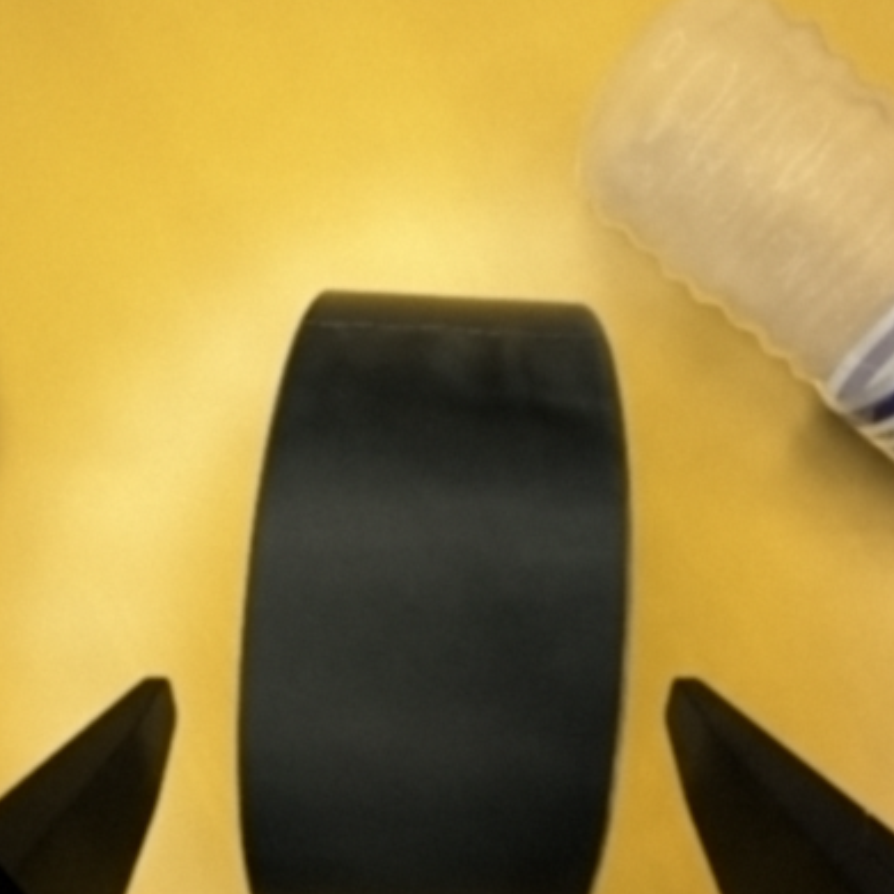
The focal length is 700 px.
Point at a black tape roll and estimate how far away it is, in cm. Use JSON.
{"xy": [365, 675], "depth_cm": 8.8}
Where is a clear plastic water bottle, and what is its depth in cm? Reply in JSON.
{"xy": [670, 136], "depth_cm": 16.7}
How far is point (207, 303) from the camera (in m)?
0.222
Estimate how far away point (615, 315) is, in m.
0.218
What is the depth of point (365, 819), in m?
0.092
